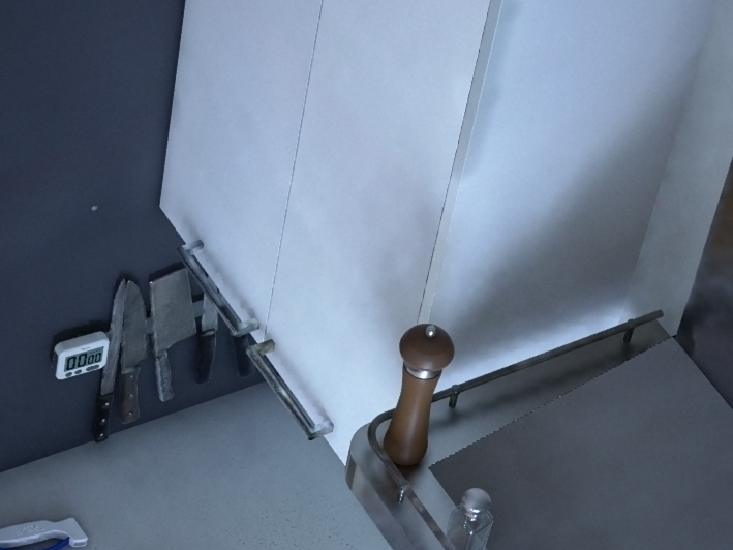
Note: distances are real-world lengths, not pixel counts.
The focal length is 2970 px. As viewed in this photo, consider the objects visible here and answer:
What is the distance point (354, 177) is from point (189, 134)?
45.6 centimetres

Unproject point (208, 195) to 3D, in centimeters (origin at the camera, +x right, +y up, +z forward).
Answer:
(-21.6, 10.8, 406.8)

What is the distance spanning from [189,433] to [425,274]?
1.100 meters

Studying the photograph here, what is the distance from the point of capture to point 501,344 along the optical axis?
3.744 meters

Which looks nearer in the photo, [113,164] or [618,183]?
[618,183]

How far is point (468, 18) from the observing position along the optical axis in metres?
3.306

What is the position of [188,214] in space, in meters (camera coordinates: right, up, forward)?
(-0.248, 0.084, 4.145)

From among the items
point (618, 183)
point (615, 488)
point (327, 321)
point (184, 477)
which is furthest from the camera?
point (184, 477)

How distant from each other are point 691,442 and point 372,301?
1.873 ft

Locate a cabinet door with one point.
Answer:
(213, 105)

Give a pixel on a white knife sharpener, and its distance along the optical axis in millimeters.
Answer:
[46, 526], 4417 millimeters

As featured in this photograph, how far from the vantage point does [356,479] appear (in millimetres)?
3567

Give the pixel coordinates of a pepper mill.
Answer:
[426, 367]

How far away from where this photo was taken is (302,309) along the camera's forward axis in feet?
12.852

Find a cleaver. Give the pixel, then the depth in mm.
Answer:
[168, 302], 4380 mm

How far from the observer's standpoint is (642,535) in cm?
334.4

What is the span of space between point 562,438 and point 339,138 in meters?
0.503

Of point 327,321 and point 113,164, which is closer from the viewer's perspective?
point 327,321

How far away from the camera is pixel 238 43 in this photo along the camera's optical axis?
12.594ft

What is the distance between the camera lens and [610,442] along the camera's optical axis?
3385mm

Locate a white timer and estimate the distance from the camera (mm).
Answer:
[69,365], 4324 mm

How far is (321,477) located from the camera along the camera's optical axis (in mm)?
4577
